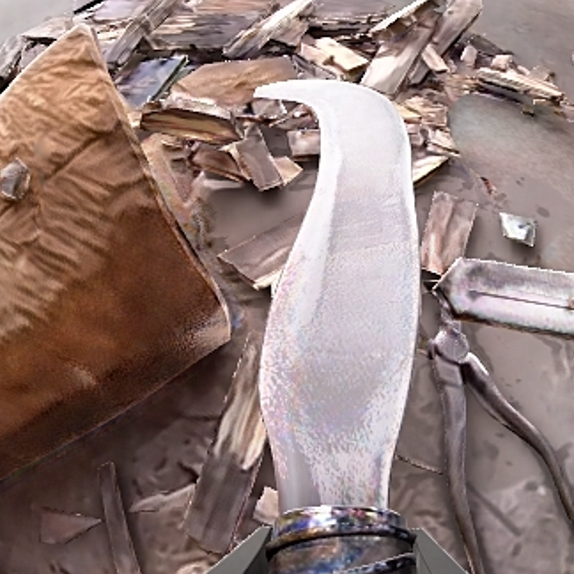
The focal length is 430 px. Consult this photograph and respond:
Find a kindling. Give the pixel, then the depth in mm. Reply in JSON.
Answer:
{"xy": [473, 287], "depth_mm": 144}

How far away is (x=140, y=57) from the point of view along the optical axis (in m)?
0.445

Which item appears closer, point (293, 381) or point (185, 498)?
point (293, 381)

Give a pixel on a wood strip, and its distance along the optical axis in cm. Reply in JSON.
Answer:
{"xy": [130, 569], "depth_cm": 19.4}

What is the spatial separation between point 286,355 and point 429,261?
17.5 centimetres

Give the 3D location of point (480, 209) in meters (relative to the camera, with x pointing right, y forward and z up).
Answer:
(0.146, 0.300, 0.057)

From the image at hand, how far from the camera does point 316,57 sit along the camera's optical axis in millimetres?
416

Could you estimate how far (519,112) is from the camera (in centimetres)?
35.5

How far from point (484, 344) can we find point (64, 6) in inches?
38.33

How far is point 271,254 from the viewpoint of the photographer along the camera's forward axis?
0.285 metres

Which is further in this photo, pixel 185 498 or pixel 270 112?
pixel 270 112

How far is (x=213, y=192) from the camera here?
335 millimetres

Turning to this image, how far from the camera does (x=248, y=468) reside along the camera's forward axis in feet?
0.714

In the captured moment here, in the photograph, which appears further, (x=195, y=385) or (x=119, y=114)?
(x=195, y=385)

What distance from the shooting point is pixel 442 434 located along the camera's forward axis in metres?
0.226

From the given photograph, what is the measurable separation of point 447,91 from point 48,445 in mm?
438

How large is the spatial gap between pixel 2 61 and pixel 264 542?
2.097 ft

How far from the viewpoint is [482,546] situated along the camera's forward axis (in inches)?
7.48

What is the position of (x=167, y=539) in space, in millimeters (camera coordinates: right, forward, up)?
(-70, 209, -140)
